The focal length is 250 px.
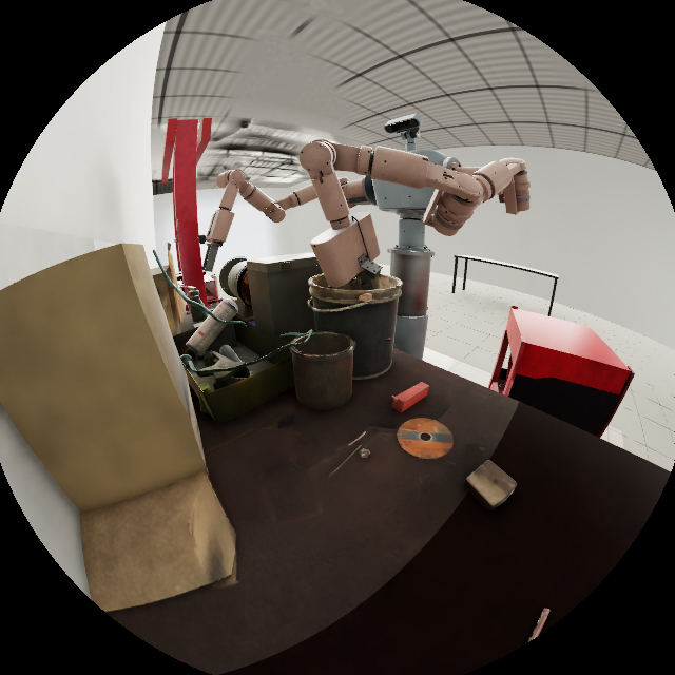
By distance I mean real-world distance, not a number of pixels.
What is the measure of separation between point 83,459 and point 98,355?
0.459 ft

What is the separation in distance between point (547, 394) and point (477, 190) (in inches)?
23.61

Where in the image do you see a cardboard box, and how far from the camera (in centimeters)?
(128,442), 19.3 centimeters

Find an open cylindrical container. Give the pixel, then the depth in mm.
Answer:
(316, 388), 401 mm

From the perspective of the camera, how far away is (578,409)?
47.3 centimetres

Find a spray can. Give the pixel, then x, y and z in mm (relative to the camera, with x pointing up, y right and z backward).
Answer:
(206,330), at (17, -330, -564)

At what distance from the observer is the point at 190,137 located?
732mm

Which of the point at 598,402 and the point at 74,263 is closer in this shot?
the point at 74,263

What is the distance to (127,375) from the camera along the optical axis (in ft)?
0.603

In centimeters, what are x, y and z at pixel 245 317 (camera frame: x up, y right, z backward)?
(7.2, -33.9, -86.6)

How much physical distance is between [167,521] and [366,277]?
0.551 meters

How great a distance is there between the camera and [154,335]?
199 mm

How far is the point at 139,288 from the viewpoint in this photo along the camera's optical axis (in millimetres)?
187

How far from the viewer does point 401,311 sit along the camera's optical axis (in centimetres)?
90.5

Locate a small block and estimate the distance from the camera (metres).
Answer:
(486,485), 0.237 metres

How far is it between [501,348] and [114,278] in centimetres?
119.9

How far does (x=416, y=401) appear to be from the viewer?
0.428 m

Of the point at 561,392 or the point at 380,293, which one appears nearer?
the point at 380,293

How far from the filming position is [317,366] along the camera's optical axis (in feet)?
1.256

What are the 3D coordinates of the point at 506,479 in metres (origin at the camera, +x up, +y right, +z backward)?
(-0.188, 0.225, -0.237)
